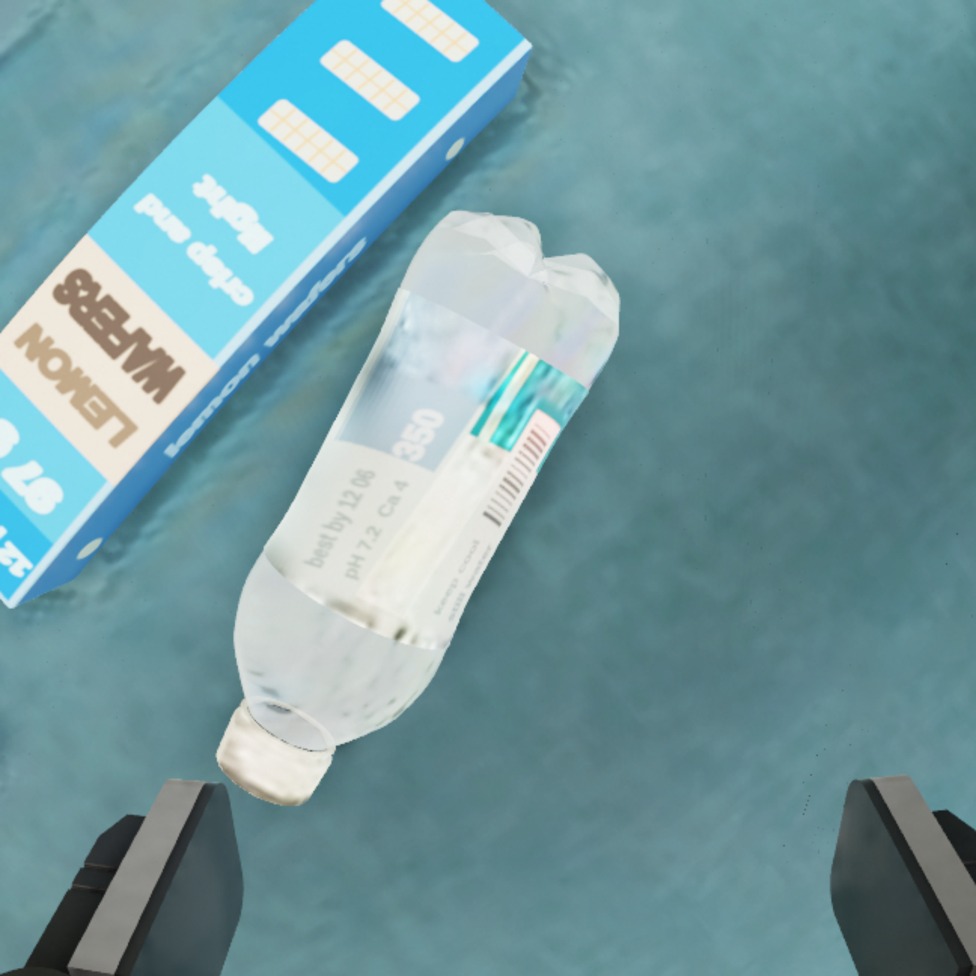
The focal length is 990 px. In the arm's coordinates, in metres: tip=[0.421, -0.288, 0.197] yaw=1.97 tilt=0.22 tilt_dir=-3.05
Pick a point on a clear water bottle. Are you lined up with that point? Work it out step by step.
Clear water bottle: at (509, 372)
Where the gripper would land: (484, 573)
Offset right in the image: about 0.004 m
Offset up in the image: about 0.061 m
Image right, in the arm's axes = (cos(yaw), sin(yaw)) = (cos(1.97), sin(1.97)) = (-0.389, 0.921)
Image up, in the arm's axes = (-sin(yaw), cos(yaw)) = (-0.921, -0.389)
Move = offset right * image right + offset up * image up = 0.004 * (-0.389, 0.921) + 0.061 * (-0.921, -0.389) = (-0.058, -0.020) m
New position = tip + move = (0.421, -0.288) + (-0.058, -0.020) = (0.363, -0.308) m
Length of the move = sqrt((-0.058)^2 + (-0.020)^2) = 0.061 m
Lined up (within 0.02 m)? 0.061 >= 0.02, so no
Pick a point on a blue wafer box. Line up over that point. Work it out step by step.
Blue wafer box: at (387, 65)
Where the gripper would land: (484, 573)
Offset right in the image: about -0.027 m
Offset up in the image: about 0.142 m
Image right, in the arm's axes = (cos(yaw), sin(yaw)) = (cos(1.97), sin(1.97)) = (-0.389, 0.921)
Image up, in the arm's axes = (-sin(yaw), cos(yaw)) = (-0.921, -0.389)
Move = offset right * image right + offset up * image up = -0.027 * (-0.389, 0.921) + 0.142 * (-0.921, -0.389) = (-0.120, -0.080) m
New position = tip + move = (0.421, -0.288) + (-0.120, -0.080) = (0.301, -0.368) m
Length of the move = sqrt((-0.120)^2 + (-0.080)^2) = 0.144 m
Lined up to begin with (within 0.02 m)? 0.144 >= 0.02, so no
